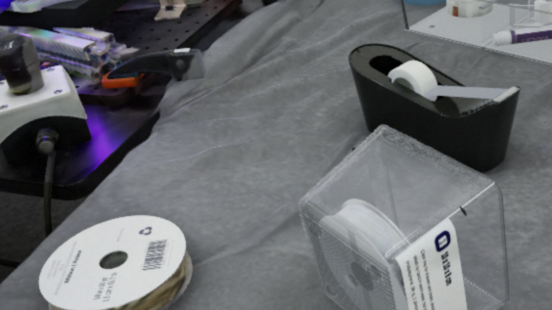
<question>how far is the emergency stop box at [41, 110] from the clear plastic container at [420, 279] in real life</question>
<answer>As the crow flies, the clear plastic container at [420, 279] to the emergency stop box at [41, 110] is 16.4 inches.</answer>
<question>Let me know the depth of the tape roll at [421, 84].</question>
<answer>The tape roll at [421, 84] lies at roughly 21.9 inches from the camera.</answer>
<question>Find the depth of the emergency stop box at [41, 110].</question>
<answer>The depth of the emergency stop box at [41, 110] is 25.2 inches.</answer>
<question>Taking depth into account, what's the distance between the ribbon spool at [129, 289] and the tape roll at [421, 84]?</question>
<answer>Taking depth into account, the ribbon spool at [129, 289] and the tape roll at [421, 84] are 10.9 inches apart.</answer>
